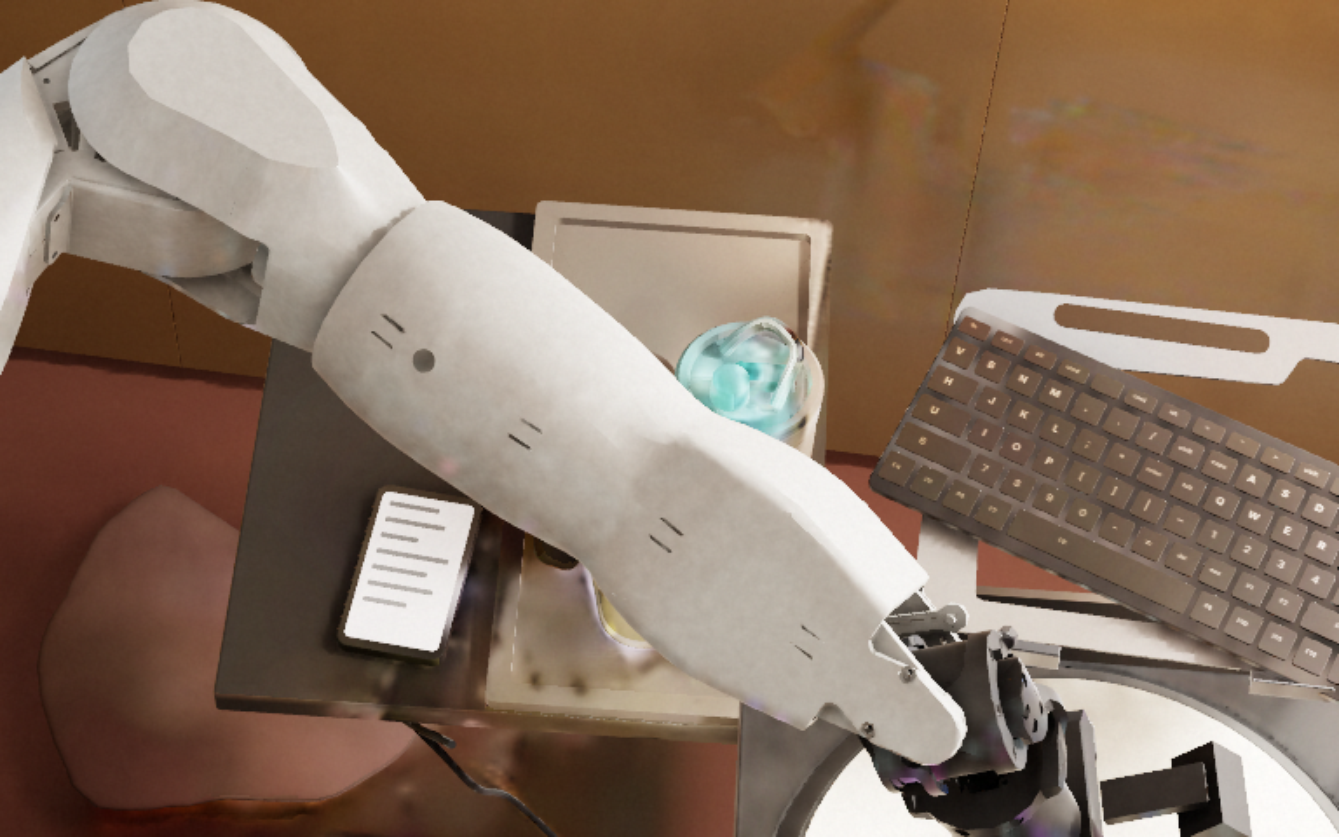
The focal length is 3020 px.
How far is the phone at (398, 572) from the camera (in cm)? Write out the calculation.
Actual size ~ 7.5 cm
Opposite edges: (357, 562), (463, 589)
Size in pixels = sqrt((463 - 357)**2 + (589 - 562)**2) = 109 px
Depth = focal length * actual size / size in pixels = 3020 * 7.5 / 109 = 207.8 cm
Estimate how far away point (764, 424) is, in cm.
190.7
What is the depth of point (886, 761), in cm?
128.5
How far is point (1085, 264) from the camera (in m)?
2.535
